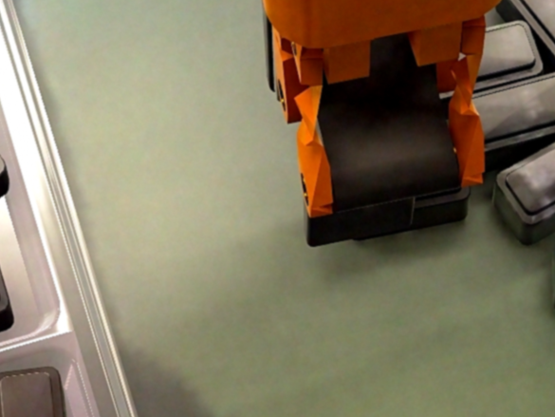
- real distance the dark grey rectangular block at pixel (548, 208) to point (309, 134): 130 millimeters.
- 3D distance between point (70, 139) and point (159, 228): 30 millimeters.
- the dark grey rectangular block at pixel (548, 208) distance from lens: 581 millimeters.
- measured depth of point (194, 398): 577 millimeters.
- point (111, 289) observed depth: 587 millimeters.
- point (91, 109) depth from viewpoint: 605 millimeters.
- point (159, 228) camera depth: 593 millimeters.
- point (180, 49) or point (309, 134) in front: Point (309, 134).
